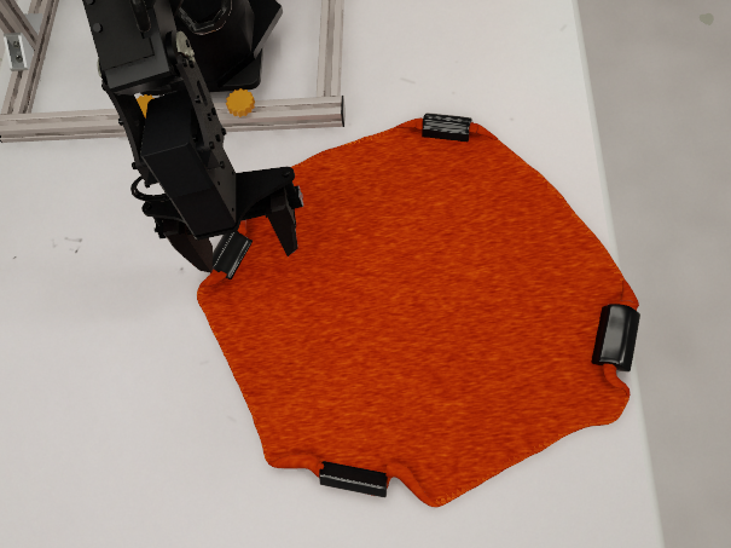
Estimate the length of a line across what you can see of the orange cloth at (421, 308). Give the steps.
Physical size ≈ 30.3 cm
Endpoints: (243, 396), (588, 227)
Apparent size = √((588 - 243)² + (396 - 227)²) = 384 px
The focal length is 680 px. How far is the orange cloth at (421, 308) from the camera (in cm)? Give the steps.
Depth = focal length · physical size / apparent size = 680 · 30.3 / 384 = 53.7 cm
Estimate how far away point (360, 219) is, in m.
0.576
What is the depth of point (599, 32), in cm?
148.0
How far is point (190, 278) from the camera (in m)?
0.586
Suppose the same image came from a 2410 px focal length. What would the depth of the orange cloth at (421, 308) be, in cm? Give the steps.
Depth = focal length · physical size / apparent size = 2410 · 30.3 / 384 = 190.2 cm
